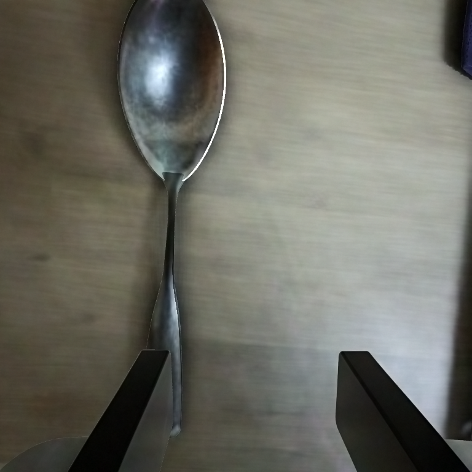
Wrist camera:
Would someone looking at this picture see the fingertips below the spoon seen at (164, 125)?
Yes.
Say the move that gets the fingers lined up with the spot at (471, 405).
Right by 4.7 inches / down by 2.4 inches.
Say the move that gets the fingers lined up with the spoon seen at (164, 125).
Left by 1.3 inches / up by 3.0 inches.
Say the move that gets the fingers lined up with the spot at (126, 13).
Left by 1.9 inches / up by 4.7 inches.
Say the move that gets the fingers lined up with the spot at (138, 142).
Left by 1.7 inches / up by 2.7 inches.
